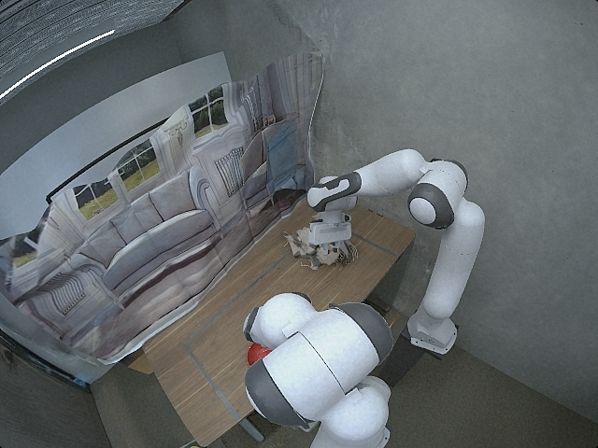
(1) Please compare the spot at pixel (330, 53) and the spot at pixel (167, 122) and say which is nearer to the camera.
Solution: the spot at pixel (167, 122)
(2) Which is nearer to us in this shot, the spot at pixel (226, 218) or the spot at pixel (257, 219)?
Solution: the spot at pixel (226, 218)
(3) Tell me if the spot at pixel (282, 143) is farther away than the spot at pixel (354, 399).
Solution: yes
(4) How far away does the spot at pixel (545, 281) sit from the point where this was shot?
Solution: 81.6cm
